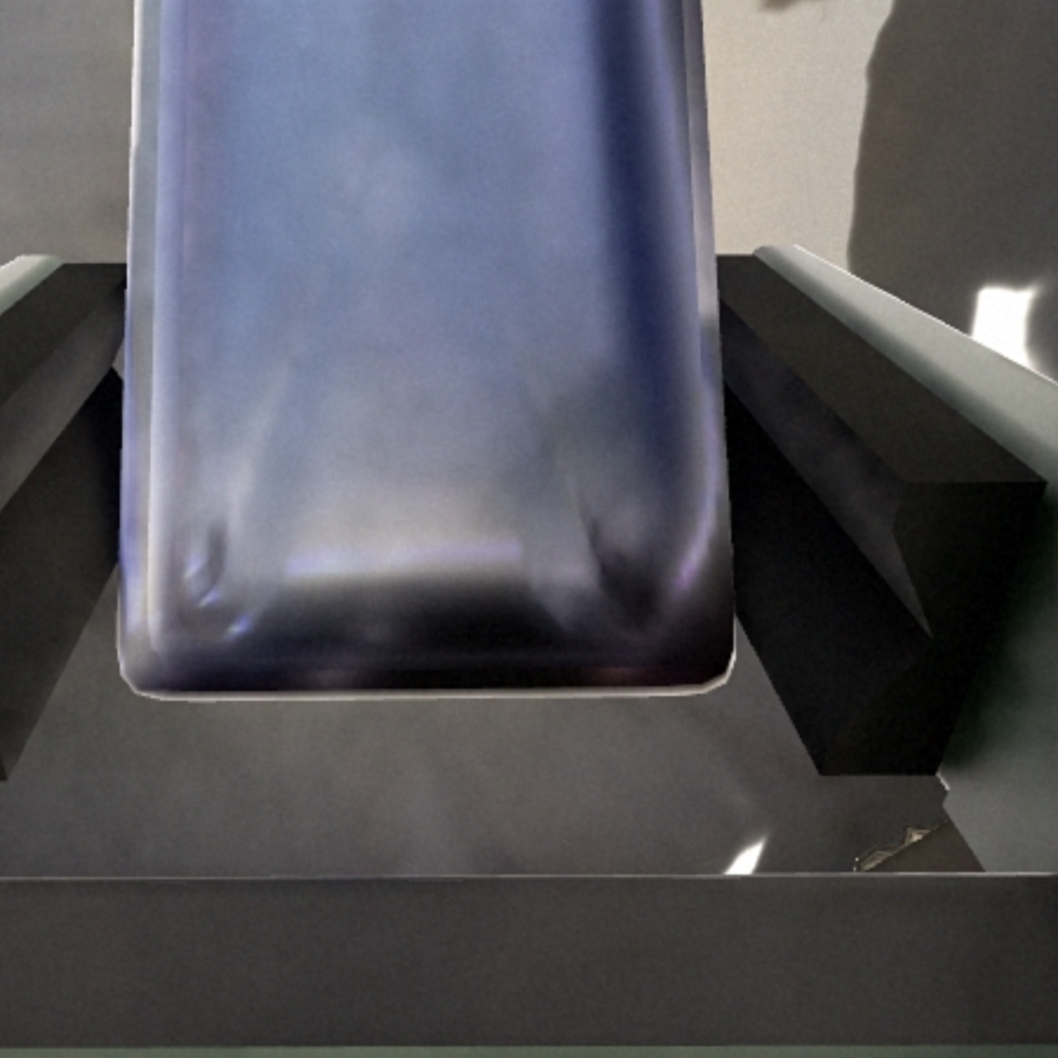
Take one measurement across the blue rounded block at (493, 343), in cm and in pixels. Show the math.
True size ~ 5.1 cm
Edges: (125, 343), (718, 343)
Apparent size = 718 - 125 = 593 px
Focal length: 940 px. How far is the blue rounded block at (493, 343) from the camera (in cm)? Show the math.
Distance = focal length * true size / apparent size = 940 * 5.1 / 593 = 8.1 cm
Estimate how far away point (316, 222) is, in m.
0.090
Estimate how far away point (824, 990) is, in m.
0.024
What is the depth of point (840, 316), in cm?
7.4
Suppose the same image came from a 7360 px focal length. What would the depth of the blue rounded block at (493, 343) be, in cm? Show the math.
Distance = focal length * true size / apparent size = 7360 * 5.1 / 593 = 63.3 cm
